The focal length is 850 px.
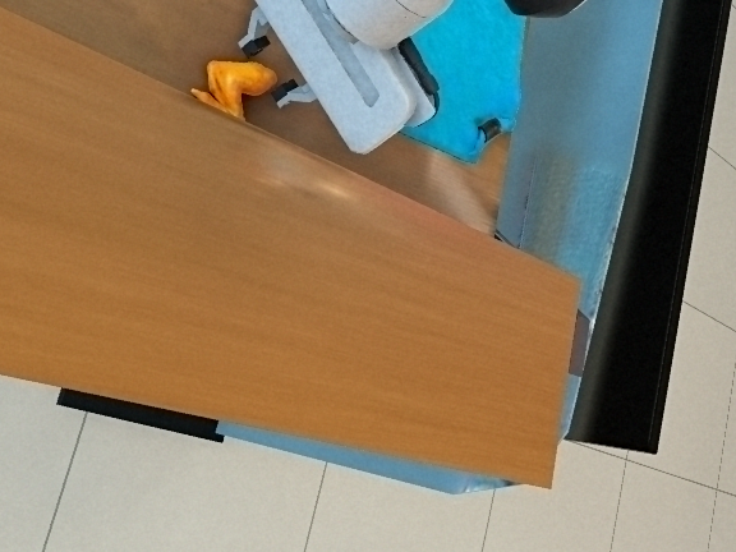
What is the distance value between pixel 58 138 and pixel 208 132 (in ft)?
0.33

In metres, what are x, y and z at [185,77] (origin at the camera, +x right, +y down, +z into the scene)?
(-0.148, -0.161, 0.691)

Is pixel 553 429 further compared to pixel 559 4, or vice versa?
pixel 553 429

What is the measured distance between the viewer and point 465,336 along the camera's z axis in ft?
2.33

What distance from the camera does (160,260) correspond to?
54.1 cm

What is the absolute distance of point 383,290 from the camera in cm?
65.6

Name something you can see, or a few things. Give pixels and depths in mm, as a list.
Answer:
- orange chicken wing (249, 78): 701 mm

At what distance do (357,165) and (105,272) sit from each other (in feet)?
1.10

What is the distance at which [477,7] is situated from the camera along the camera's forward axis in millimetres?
903

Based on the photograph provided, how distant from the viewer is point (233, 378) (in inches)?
22.54

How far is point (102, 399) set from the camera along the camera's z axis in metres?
1.38

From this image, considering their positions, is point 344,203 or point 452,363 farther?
point 452,363

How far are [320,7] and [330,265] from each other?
0.616 ft

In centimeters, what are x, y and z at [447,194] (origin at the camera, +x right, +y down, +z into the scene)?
(8.2, -8.4, 87.4)

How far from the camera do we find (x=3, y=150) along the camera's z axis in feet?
1.58

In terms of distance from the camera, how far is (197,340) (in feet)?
1.83

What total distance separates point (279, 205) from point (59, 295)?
16.5cm

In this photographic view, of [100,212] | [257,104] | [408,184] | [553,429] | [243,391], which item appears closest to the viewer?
[100,212]
